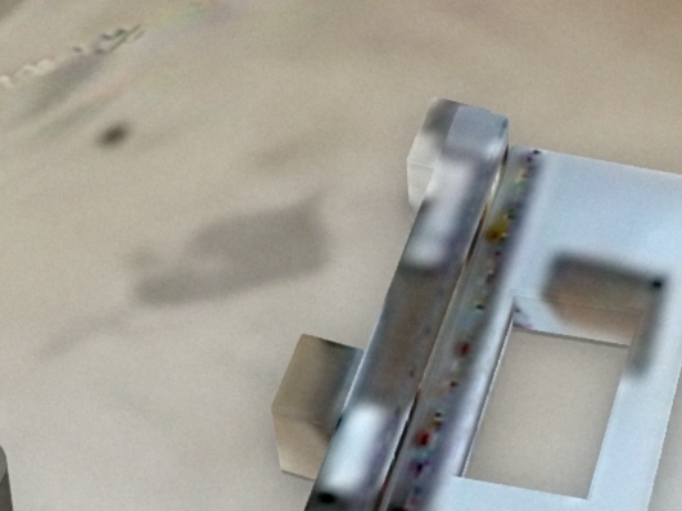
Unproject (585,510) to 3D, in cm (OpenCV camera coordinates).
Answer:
(2.6, 2.7, 18.3)

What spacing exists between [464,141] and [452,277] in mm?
20

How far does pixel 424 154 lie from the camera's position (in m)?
0.211

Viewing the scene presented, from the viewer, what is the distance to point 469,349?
0.648ft

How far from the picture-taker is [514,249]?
207mm

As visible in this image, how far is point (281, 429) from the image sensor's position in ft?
0.624

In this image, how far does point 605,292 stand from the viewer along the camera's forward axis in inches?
7.95

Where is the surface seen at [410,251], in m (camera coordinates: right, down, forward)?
(0.008, 0.000, 0.199)

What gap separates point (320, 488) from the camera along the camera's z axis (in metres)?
0.178

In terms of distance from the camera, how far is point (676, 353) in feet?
0.641

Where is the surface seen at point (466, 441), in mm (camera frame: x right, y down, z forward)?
(14, 20, 191)

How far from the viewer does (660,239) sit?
0.207 m

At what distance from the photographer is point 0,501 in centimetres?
14.6
